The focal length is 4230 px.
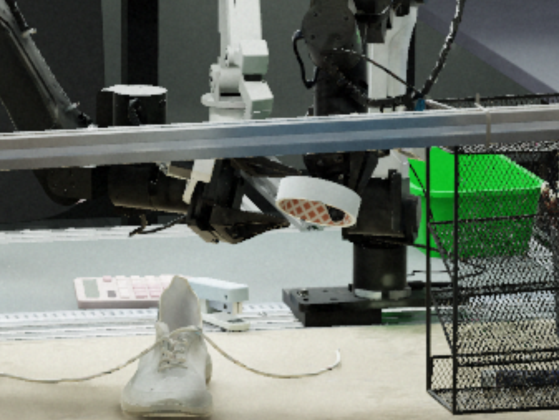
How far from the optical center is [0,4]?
14.899ft

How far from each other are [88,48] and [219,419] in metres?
2.007

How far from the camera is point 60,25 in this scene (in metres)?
6.299

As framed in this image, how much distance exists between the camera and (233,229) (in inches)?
175.39

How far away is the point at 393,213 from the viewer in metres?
4.763

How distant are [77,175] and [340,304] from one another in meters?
0.439

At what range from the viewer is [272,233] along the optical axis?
529.0cm

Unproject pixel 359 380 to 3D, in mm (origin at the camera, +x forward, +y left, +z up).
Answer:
(4539, -86, -184)

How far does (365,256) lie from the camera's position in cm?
480.5

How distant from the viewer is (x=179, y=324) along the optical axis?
4528 mm

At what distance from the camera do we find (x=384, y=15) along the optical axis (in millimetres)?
4501

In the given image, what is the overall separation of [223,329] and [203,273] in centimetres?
28.5

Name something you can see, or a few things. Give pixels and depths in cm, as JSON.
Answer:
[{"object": "white tape roll", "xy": [304, 190], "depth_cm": 437.7}, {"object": "white shoe", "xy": [161, 389], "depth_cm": 435.3}, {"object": "pink calculator", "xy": [108, 289], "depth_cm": 491.6}]

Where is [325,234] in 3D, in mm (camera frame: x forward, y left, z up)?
(5283, -58, -31)

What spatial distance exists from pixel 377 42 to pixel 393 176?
10.58 inches
